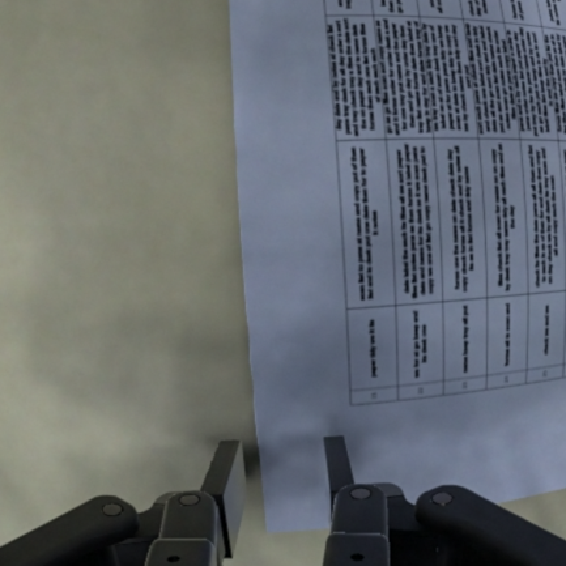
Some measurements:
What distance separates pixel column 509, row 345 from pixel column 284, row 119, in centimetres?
10.6 centimetres

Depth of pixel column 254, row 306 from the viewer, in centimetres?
15.5 centimetres

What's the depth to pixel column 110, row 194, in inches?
6.0 inches

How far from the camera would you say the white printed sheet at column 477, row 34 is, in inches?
5.8 inches

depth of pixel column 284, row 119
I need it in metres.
0.149 metres

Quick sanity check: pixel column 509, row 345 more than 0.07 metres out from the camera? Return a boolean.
true

